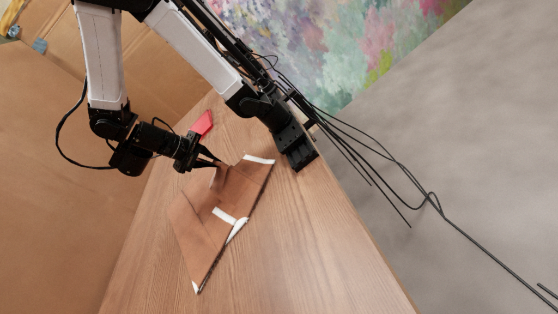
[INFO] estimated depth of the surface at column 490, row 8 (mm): 1483
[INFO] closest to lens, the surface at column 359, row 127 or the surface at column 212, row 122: surface at column 212, row 122
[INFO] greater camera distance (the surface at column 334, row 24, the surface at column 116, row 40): surface at column 334, row 24
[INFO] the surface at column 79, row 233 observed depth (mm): 848
